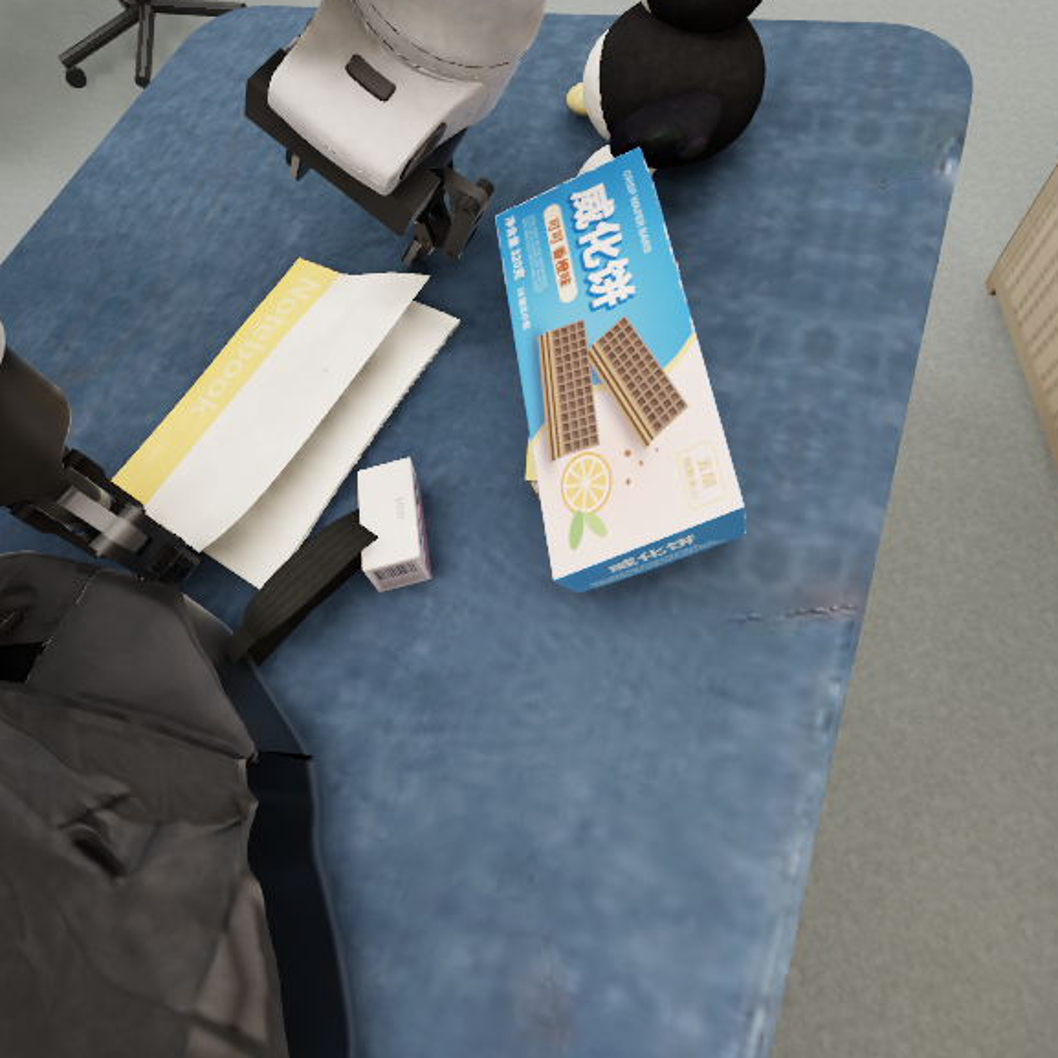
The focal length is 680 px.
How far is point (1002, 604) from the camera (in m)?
1.00
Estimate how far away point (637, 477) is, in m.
0.29
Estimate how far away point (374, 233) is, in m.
0.52
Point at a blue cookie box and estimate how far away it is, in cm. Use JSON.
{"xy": [578, 252], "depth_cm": 35.2}
